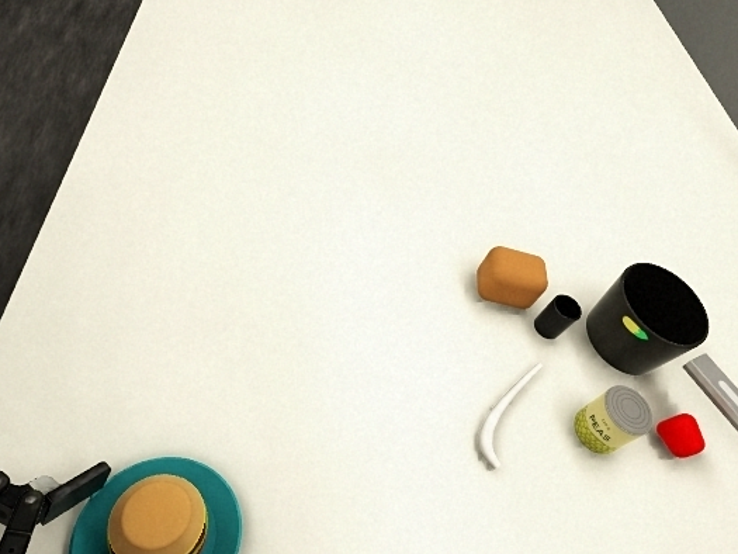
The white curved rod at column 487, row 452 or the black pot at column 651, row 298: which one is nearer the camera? white curved rod
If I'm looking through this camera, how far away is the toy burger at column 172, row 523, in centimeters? 29.3
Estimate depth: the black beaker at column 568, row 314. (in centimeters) 51.9
